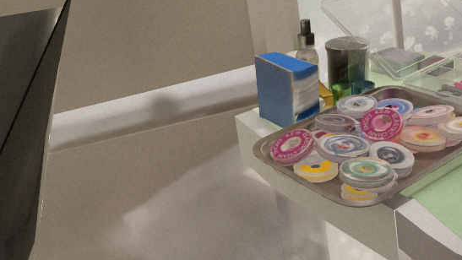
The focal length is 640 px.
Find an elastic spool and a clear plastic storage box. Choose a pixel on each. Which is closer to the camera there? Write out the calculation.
Elastic spool: pixel (351, 143), depth ≈ 75.8 cm
Clear plastic storage box: pixel (400, 8), depth ≈ 108.2 cm
Comparison: 75.8 < 108.2
Closer: elastic spool
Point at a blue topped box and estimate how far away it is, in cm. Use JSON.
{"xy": [291, 102], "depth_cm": 87.0}
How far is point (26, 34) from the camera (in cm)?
59.7
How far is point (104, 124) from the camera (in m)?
1.083
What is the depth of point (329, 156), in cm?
74.1
